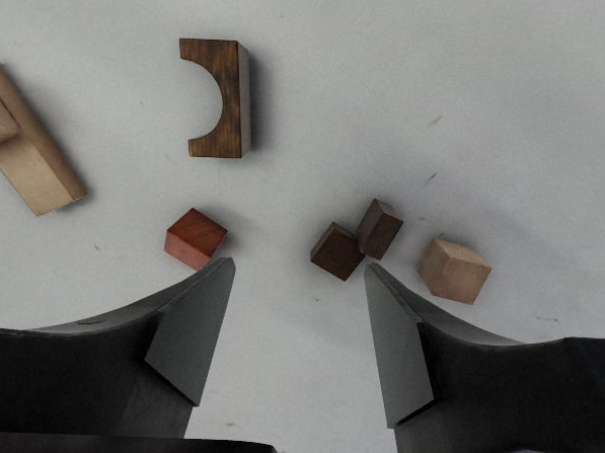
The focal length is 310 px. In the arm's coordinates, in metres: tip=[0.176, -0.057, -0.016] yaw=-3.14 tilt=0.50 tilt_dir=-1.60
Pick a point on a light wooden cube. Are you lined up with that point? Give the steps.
Light wooden cube: at (452, 276)
Where the gripper would land: (302, 205)
Error right in the picture ≈ 0.098 m
Error up in the picture ≈ -0.036 m
Picture right, in the arm's axes = (cos(yaw), sin(yaw)) = (cos(-3.14), sin(-3.14)) = (-1.000, -0.002)
Picture up, in the arm's axes = (-sin(yaw), cos(yaw)) = (0.002, -1.000)
Move = error right × picture right + error up × picture up = 0.098 × (-1.000, -0.002) + (-0.036) × (0.002, -1.000) = (-0.098, 0.036) m
Target = tip + move = (0.176, -0.057) + (-0.098, 0.036) = (0.078, -0.021) m
Distance to move = √((-0.098)² + 0.036²) = 0.104 m
Lined up (within 0.02 m)? 0.104 ≥ 0.02, so no
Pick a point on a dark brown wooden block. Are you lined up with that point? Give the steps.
Dark brown wooden block: at (226, 57)
Where the gripper would land: (302, 205)
Error right in the picture ≈ -0.040 m
Error up in the picture ≈ 0.089 m
Picture right, in the arm's axes = (cos(yaw), sin(yaw)) = (cos(-3.14), sin(-3.14)) = (-1.000, -0.002)
Picture up, in the arm's axes = (-sin(yaw), cos(yaw)) = (0.002, -1.000)
Move = error right × picture right + error up × picture up = -0.040 × (-1.000, -0.002) + 0.089 × (0.002, -1.000) = (0.040, -0.089) m
Target = tip + move = (0.176, -0.057) + (0.040, -0.089) = (0.216, -0.146) m
Distance to move = √(0.040² + (-0.089)²) = 0.098 m
Lined up (within 0.02 m)? 0.098 ≥ 0.02, so no
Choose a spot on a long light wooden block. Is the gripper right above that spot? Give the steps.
Long light wooden block: at (35, 159)
Where the gripper would land: (302, 205)
Error right in the picture ≈ -0.164 m
Error up in the picture ≈ 0.031 m
Picture right, in the arm's axes = (cos(yaw), sin(yaw)) = (cos(-3.14), sin(-3.14)) = (-1.000, -0.002)
Picture up, in the arm's axes = (-sin(yaw), cos(yaw)) = (0.002, -1.000)
Move = error right × picture right + error up × picture up = -0.164 × (-1.000, -0.002) + 0.031 × (0.002, -1.000) = (0.164, -0.031) m
Target = tip + move = (0.176, -0.057) + (0.164, -0.031) = (0.340, -0.088) m
Distance to move = √(0.164² + (-0.031)²) = 0.167 m
Lined up (within 0.02 m)? 0.167 ≥ 0.02, so no
